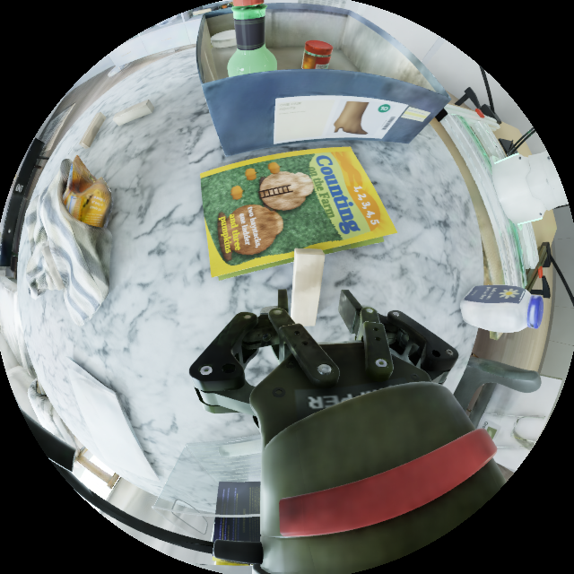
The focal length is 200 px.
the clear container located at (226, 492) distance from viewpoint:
121 mm
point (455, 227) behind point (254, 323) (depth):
113 mm
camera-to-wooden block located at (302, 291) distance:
182 mm
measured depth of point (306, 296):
185 mm
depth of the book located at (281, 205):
195 mm
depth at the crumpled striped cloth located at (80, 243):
135 mm
